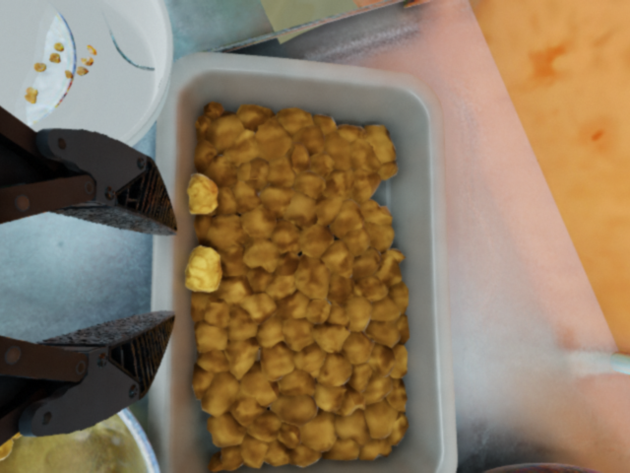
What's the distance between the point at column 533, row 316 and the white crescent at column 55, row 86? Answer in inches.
16.2 inches or so.
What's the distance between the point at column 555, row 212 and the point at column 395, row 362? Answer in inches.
8.3 inches or so.
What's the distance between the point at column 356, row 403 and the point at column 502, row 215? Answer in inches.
8.2 inches or so.
